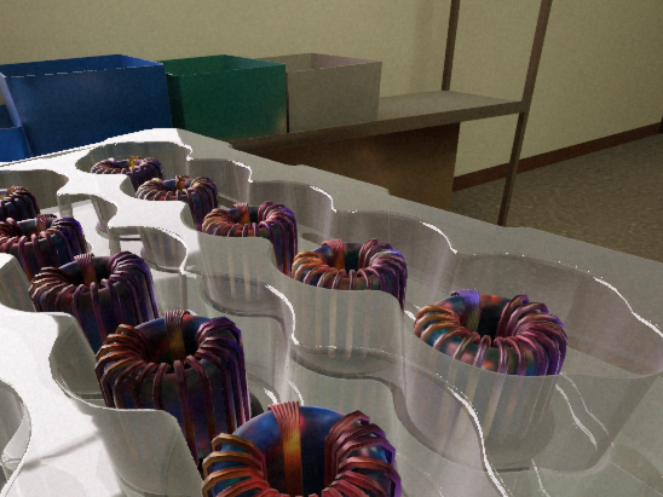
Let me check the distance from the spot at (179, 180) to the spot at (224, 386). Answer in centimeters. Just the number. 12.4
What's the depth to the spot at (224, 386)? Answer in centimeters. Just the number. 9.2
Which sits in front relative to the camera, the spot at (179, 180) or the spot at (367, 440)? spot at (367, 440)
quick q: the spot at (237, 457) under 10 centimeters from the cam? Yes.
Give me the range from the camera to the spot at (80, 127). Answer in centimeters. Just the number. 110.1
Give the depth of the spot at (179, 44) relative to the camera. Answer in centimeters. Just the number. 160.9
